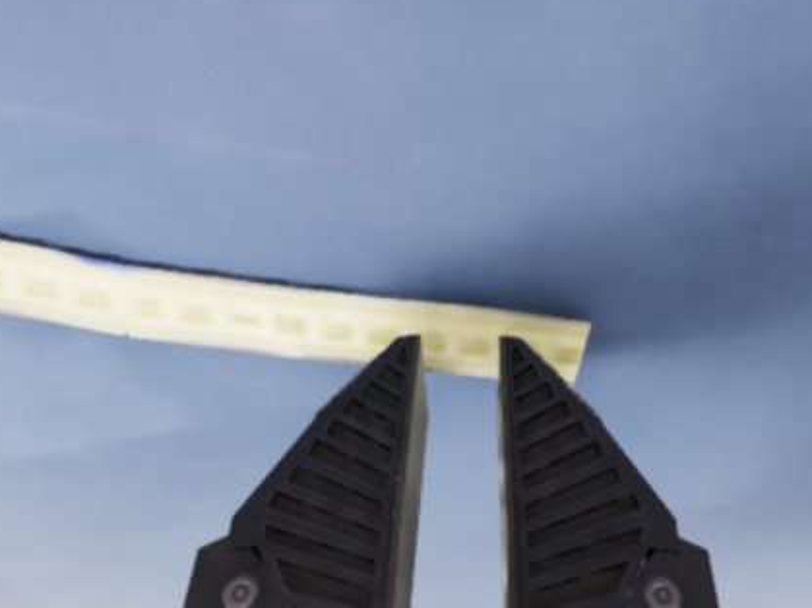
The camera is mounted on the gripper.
Determine which is closer to the fingertips between the yellow measuring tape at x=367, y=320 and pixel x=223, y=138.
the yellow measuring tape at x=367, y=320

Test item: indicate whether pixel x=402, y=295 is located left or right of the gripper.
left

